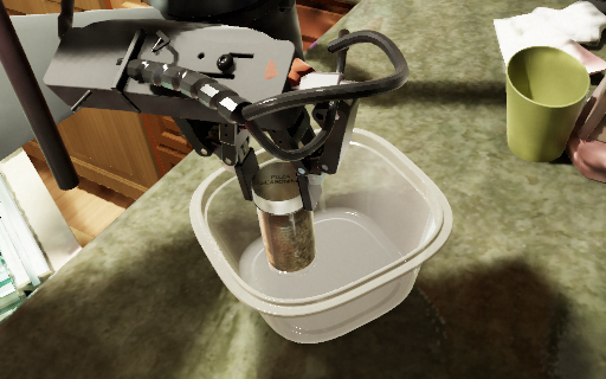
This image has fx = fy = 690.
The estimated depth of the point at <238, 129> from the camera is 46.8 cm.
For the spice jar at <281, 244> versus the olive-green cup at <548, 74>, the deeper object is the olive-green cup.
The depth of the point at <109, 182> is 194.8 cm.
